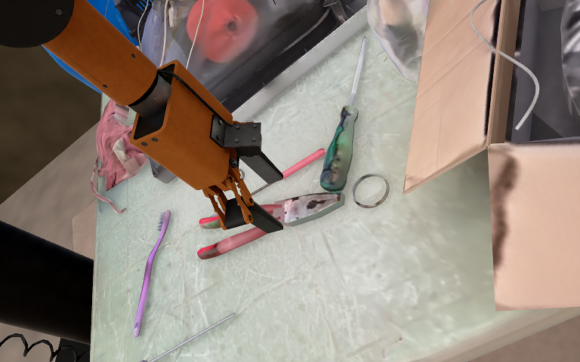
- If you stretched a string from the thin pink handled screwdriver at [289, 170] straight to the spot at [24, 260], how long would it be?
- 49 cm
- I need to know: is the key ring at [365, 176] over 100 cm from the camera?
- no
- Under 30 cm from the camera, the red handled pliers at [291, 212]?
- no
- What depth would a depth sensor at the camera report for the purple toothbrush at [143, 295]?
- 59 cm
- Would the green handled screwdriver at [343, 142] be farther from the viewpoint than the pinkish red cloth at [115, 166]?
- no
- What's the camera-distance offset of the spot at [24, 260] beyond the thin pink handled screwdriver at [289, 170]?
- 16 cm
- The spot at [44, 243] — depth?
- 78 cm
